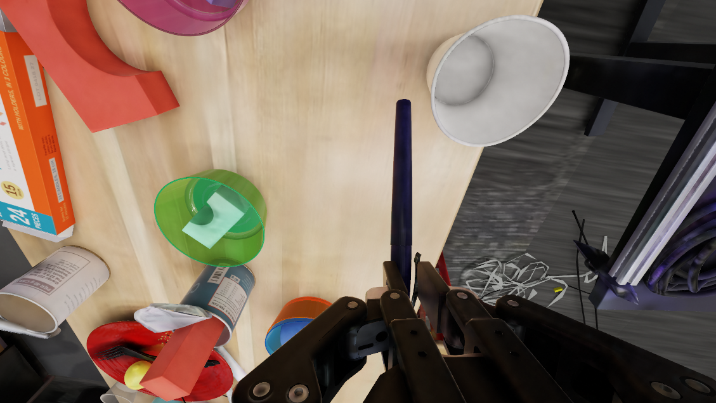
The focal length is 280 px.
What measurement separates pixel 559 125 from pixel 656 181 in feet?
3.20

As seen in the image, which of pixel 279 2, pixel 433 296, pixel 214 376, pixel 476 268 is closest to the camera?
pixel 433 296

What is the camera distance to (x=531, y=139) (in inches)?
49.72

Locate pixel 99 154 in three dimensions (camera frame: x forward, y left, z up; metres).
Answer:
(0.311, 0.297, 0.053)

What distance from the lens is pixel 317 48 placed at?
25.4 cm

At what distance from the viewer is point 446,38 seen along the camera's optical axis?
0.814 feet

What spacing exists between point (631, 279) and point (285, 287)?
535 mm

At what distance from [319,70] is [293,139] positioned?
0.07 metres

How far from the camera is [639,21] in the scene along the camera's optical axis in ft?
3.29

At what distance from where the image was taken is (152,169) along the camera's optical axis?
31.9cm

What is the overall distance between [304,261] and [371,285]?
104 millimetres

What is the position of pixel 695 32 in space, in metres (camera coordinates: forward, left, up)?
(1.099, -1.240, 0.619)

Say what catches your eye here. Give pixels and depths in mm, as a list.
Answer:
- red block (126, 94): 242 mm
- white cup (527, 65): 209 mm
- white container (48, 280): 336 mm
- dark purple pen (402, 214): 163 mm
- metal can (208, 295): 330 mm

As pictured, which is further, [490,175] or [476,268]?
[476,268]

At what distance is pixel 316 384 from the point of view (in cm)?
7.4

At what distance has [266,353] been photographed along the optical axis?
50.3 centimetres

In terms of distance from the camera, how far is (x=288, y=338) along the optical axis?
0.40 m

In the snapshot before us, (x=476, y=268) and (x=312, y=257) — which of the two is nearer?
(x=312, y=257)
